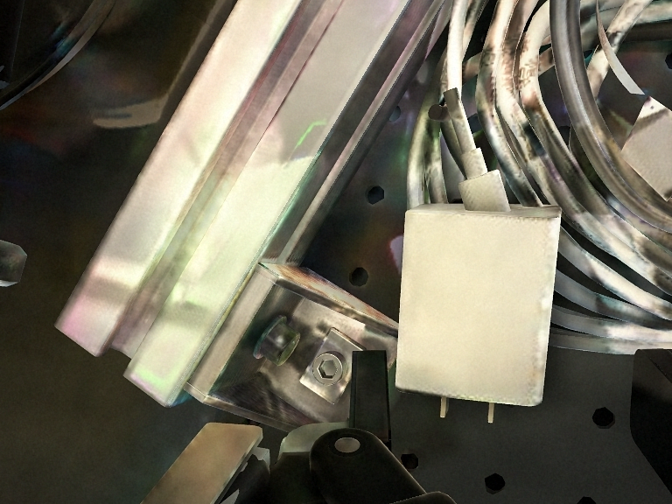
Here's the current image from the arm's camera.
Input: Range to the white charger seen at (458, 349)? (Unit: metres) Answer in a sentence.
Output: Along the camera's viewing axis, the white charger seen at (458, 349) is 0.183 m out.
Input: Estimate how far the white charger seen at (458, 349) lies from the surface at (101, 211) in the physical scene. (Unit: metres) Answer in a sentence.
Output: The distance separating the surface at (101, 211) and the white charger seen at (458, 349) is roughly 0.140 m.
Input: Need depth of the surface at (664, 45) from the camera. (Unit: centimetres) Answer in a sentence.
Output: Relative to the camera, the surface at (664, 45) sits at a depth of 20.2 cm.
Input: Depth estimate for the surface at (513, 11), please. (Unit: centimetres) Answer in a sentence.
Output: From the lens, the surface at (513, 11) is about 19.5 cm away.
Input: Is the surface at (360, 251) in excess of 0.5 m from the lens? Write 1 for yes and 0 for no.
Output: 0
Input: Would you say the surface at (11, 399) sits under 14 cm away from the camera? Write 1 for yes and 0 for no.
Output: 0
